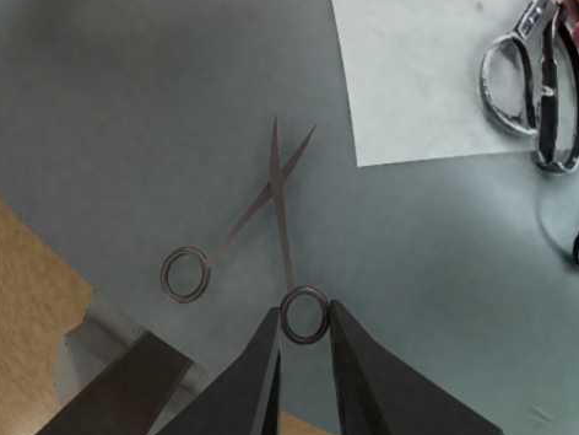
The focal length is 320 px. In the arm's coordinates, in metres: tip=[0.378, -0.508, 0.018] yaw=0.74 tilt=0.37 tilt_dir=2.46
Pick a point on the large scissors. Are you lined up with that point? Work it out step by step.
Large scissors: pixel (574, 154)
Spot straight below the gripper: (306, 292)
Offset right in the image ≈ 0.138 m
Offset up in the image ≈ 0.062 m
Image right, in the arm's axes = (cos(yaw), sin(yaw)) = (cos(0.74), sin(0.74)) = (0.738, 0.674)
Image up, in the arm's axes = (-sin(yaw), cos(yaw)) = (-0.674, 0.738)
Move = offset right × image right + offset up × image up = 0.138 × (0.738, 0.674) + 0.062 × (-0.674, 0.738) = (0.060, 0.139) m
Target = tip + move = (0.378, -0.508) + (0.060, 0.139) = (0.438, -0.369) m
Length of the move = √(0.060² + 0.139²) = 0.151 m
Lined up (within 0.02 m)? 0.151 ≥ 0.02, so no
